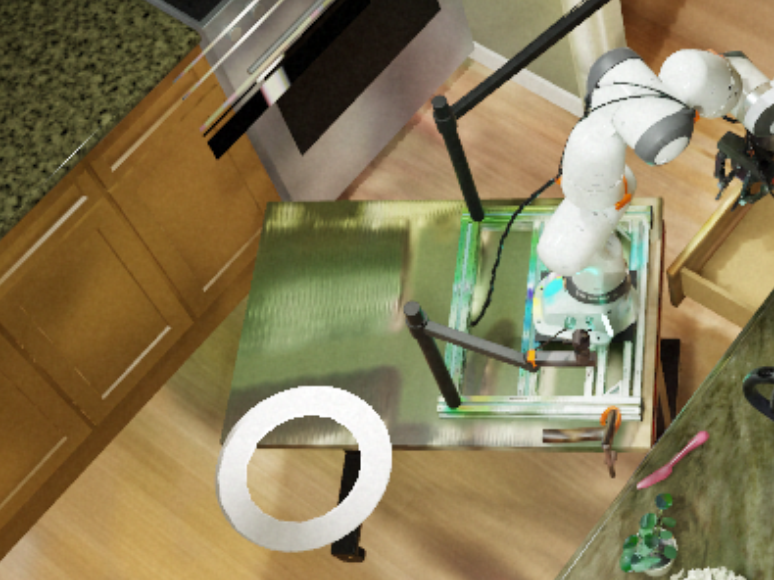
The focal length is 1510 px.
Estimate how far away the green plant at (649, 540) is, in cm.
264.2
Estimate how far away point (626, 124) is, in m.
2.54
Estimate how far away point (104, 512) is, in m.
3.99
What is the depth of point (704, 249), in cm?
319.4
